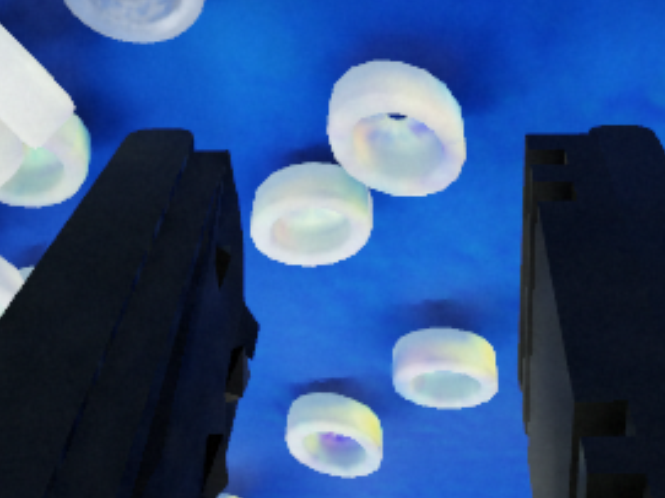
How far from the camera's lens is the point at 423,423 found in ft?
0.36

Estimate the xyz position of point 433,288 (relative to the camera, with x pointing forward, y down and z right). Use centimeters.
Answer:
(9.4, 0.3, 0.8)

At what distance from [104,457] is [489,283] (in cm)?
5.3

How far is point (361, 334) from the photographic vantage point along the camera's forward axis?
100mm

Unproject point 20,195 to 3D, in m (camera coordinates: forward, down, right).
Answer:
(0.081, -0.004, -0.020)

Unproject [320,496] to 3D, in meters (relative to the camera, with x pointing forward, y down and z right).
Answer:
(0.124, 0.025, -0.001)

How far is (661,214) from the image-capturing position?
2.24 inches

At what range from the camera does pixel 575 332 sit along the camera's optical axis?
48 mm

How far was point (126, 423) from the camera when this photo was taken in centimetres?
4.7

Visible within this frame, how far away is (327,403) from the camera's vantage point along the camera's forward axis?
0.10 m

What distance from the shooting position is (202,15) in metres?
0.07

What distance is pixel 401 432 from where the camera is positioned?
113 millimetres

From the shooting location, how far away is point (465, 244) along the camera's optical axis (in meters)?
0.09
